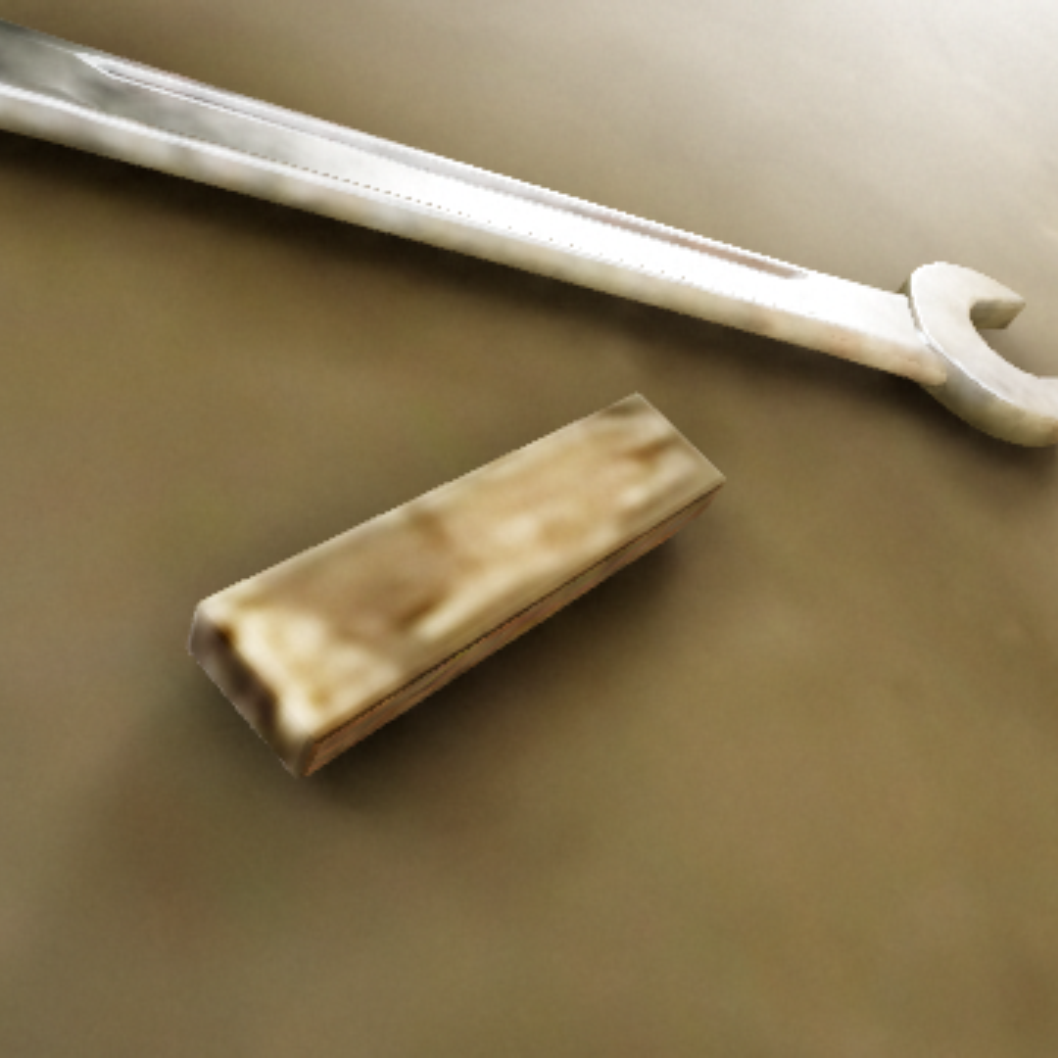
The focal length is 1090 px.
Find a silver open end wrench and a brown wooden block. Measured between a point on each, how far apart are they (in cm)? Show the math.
Silver open end wrench: pixel (45, 80), depth ≈ 11.6 cm
Brown wooden block: pixel (327, 627), depth ≈ 8.8 cm
Offset across the image ≈ 6.7 cm
Depth offset = 11.6 - 8.8 = 2.8 cm
Distance = √(offset across the image² + depth offset²) = √(6.7² + 2.8²) = 7.3 cm
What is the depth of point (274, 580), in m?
0.089
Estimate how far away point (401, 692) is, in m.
0.089
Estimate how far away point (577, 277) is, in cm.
14.2
